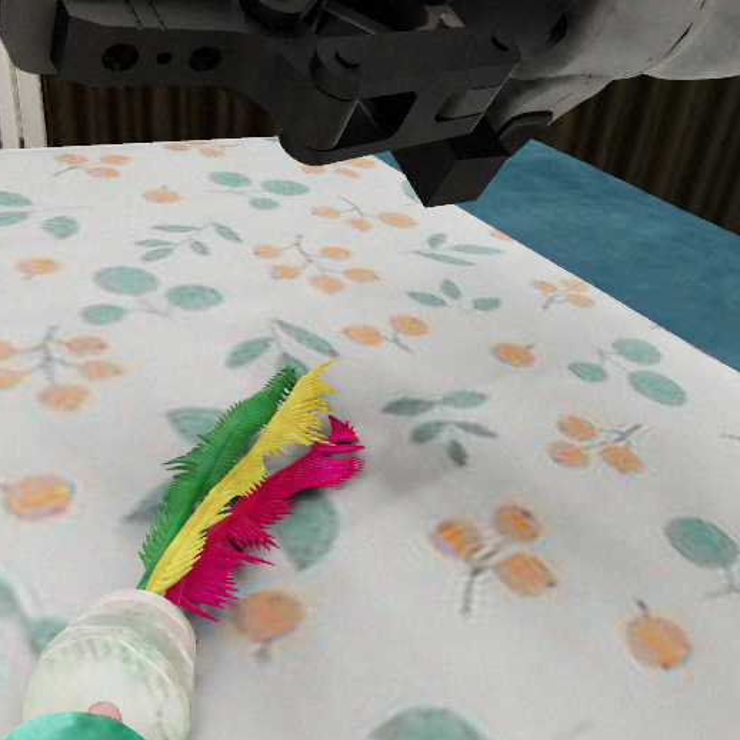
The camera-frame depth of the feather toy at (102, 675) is 8 inches.
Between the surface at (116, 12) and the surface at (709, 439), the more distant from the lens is the surface at (709, 439).
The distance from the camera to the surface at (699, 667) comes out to 10 inches.
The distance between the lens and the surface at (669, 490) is 13 inches.
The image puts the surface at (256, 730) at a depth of 9 inches.
